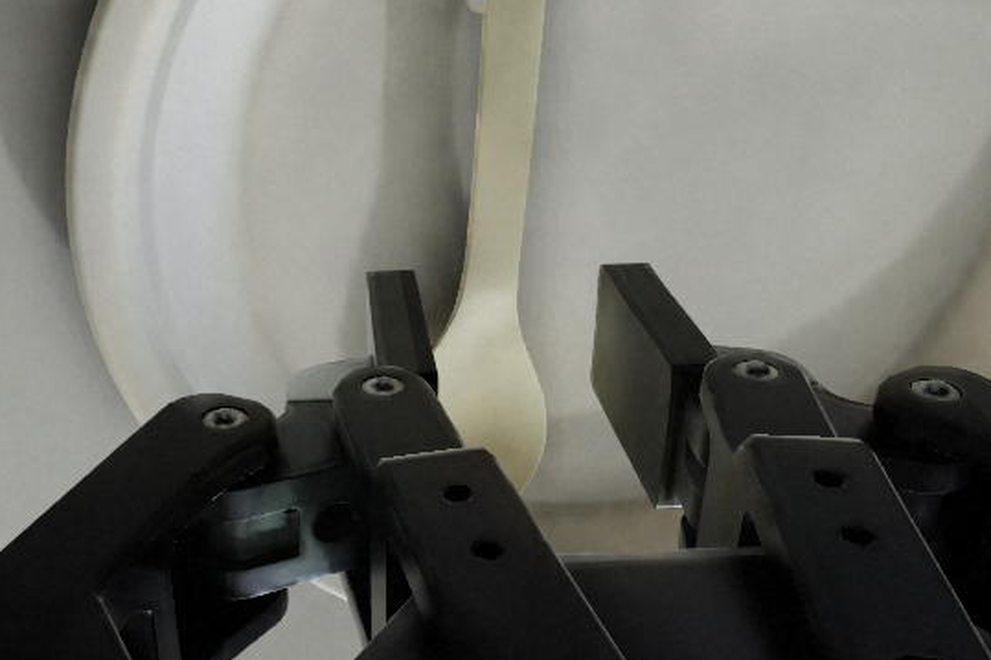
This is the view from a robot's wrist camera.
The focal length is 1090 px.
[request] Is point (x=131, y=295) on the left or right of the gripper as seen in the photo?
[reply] Left
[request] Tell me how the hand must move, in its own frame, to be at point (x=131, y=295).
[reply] Left 6.7 centimetres, down 1.6 centimetres, forward 5.3 centimetres
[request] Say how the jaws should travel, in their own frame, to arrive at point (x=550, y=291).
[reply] Right 2.3 centimetres, down 2.2 centimetres, forward 6.7 centimetres
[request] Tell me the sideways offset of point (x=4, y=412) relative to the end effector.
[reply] Left 10.3 centimetres
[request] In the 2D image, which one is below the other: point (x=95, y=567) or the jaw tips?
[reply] Point (x=95, y=567)
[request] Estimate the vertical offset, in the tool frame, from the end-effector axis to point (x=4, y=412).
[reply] Down 5.3 centimetres
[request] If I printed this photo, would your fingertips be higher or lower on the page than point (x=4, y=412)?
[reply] Higher
